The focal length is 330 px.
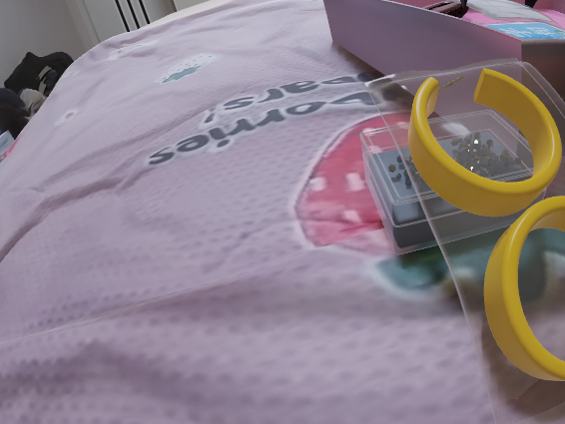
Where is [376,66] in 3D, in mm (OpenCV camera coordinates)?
(61, -98, 200)

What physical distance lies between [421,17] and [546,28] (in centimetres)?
22.3

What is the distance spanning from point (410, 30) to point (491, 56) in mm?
56

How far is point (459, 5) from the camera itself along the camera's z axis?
0.219m

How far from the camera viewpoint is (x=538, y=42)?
0.069 meters

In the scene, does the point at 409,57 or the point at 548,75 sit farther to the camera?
the point at 409,57

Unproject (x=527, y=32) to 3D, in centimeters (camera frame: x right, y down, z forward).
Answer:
(20.3, -15.6, 19.7)

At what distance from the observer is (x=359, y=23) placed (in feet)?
0.623

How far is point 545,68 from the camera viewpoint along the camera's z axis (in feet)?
0.243

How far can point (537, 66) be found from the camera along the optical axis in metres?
0.074

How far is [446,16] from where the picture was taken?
97 millimetres

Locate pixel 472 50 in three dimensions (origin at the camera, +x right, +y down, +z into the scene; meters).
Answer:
(0.066, -0.058, 0.094)

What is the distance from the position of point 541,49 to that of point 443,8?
0.631 feet

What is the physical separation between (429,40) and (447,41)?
0.014 meters

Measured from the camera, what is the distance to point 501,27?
0.212 meters

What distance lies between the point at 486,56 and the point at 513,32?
7.50 inches

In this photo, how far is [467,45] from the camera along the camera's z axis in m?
0.095

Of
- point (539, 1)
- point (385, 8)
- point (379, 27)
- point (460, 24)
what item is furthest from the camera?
point (539, 1)

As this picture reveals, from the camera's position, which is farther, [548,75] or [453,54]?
[453,54]

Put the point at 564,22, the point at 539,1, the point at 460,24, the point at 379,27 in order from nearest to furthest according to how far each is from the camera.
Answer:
the point at 460,24 < the point at 379,27 < the point at 564,22 < the point at 539,1

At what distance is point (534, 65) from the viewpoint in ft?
0.241

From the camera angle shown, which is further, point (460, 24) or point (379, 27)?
point (379, 27)

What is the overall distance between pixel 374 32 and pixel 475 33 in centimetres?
9.9
